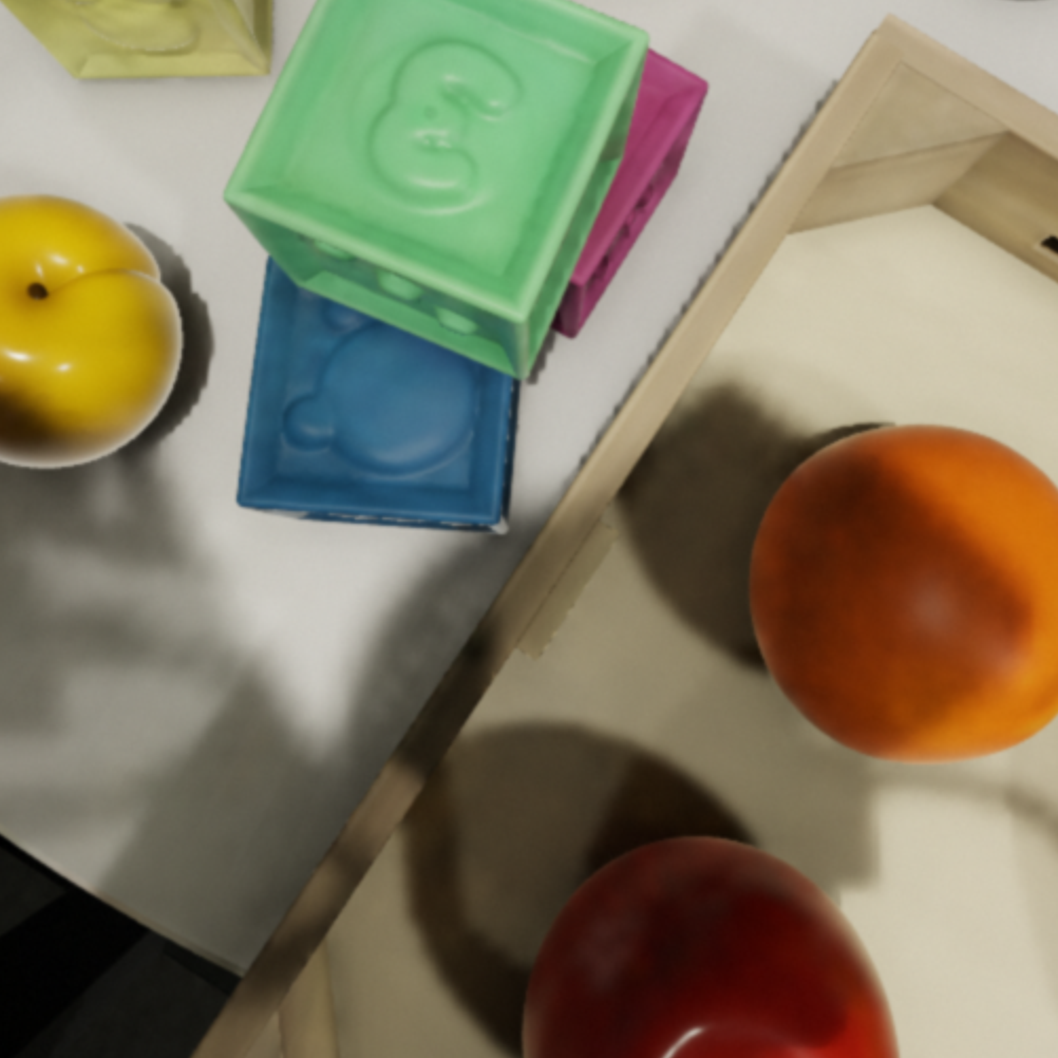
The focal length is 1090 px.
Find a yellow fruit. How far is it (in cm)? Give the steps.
Pixel: (55, 368)
Edges: (36, 192), (36, 466)
Size in the image = 466 - 192 = 274 px
Actual size ~ 6.1 cm
Depth = focal length * actual size / size in the image = 1090 * 6.1 / 274 = 24.3 cm
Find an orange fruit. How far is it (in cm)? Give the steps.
Pixel: (928, 619)
Edges: (923, 424), (923, 764)
Size in the image = 764 - 424 = 340 px
Actual size ~ 6.8 cm
Depth = focal length * actual size / size in the image = 1090 * 6.8 / 340 = 21.8 cm
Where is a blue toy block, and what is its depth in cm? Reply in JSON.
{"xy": [336, 455], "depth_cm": 22.7}
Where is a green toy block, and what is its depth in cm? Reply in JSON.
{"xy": [412, 51], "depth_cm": 18.4}
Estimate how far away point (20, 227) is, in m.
0.233
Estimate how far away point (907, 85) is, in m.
0.238
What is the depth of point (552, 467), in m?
0.278
